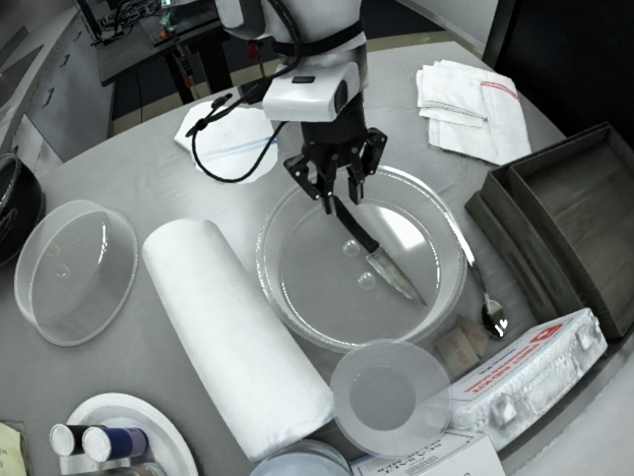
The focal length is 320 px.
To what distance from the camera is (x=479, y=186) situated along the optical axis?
0.49m

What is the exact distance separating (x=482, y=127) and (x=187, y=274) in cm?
58.1

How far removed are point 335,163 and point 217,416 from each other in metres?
0.34

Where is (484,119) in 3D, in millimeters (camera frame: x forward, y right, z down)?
(567, 344, -241)

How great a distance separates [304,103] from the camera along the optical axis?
242 millimetres

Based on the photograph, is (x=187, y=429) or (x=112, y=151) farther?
(x=112, y=151)

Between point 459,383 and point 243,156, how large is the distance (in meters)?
0.47

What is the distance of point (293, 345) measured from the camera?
0.32 metres

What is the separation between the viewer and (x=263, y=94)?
34.1 cm

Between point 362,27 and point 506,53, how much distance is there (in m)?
0.72

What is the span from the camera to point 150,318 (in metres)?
0.40

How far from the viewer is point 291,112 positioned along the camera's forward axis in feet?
0.82

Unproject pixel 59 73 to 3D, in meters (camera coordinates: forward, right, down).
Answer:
(1.214, -1.423, -0.933)

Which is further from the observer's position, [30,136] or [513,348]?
[30,136]

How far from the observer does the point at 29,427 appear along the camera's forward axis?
0.30 meters

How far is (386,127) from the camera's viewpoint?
0.56 meters

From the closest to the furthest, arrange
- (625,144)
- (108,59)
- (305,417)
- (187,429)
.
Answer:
(305,417)
(187,429)
(625,144)
(108,59)
